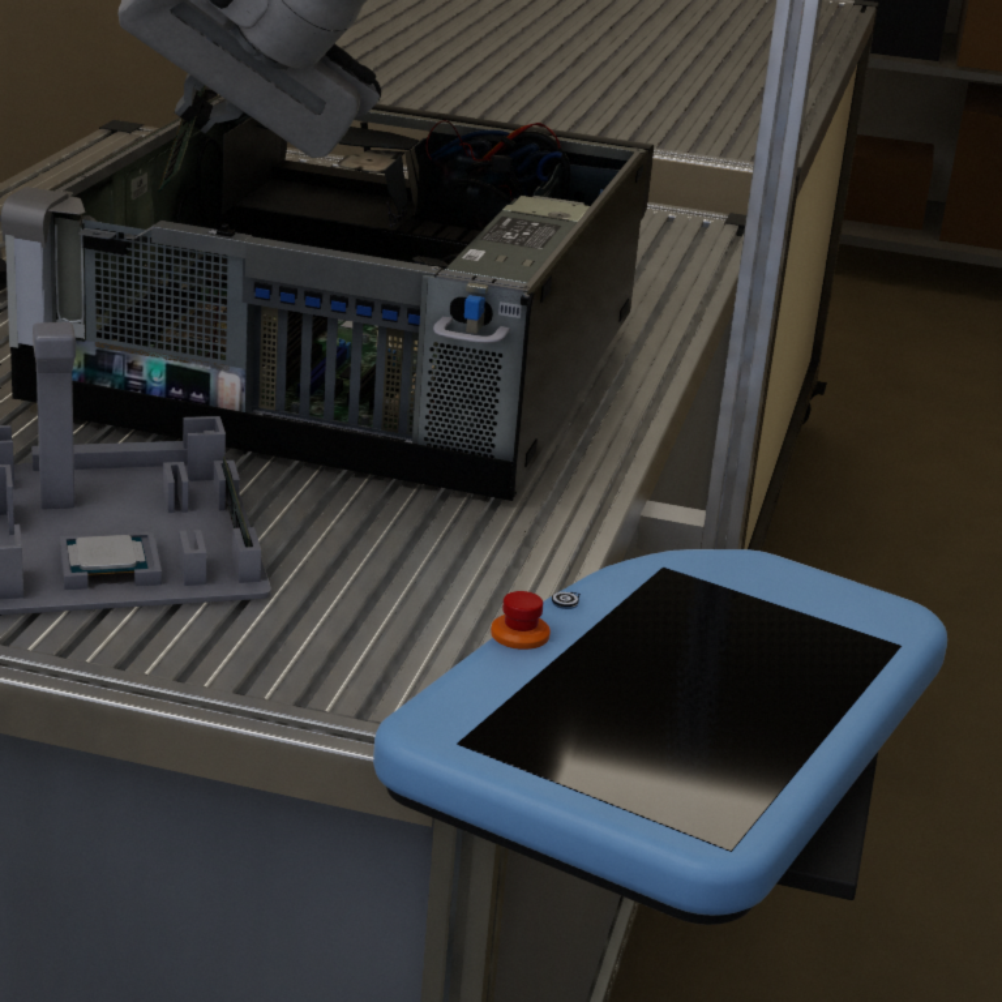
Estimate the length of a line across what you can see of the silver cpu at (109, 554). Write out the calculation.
Physical size: about 5.1 cm
Edge pixels: (69, 557), (144, 552)
Size in pixels = sqrt((144 - 69)^2 + (557 - 552)^2) = 75 px
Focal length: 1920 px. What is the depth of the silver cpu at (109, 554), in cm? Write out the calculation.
Depth = focal length * physical size / size in pixels = 1920 * 5.1 / 75 = 130.6 cm
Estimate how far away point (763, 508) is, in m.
3.06
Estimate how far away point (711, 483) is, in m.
1.51
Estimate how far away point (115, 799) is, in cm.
123.0
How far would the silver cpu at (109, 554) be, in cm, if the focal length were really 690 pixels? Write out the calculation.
Depth = focal length * physical size / size in pixels = 690 * 5.1 / 75 = 46.9 cm
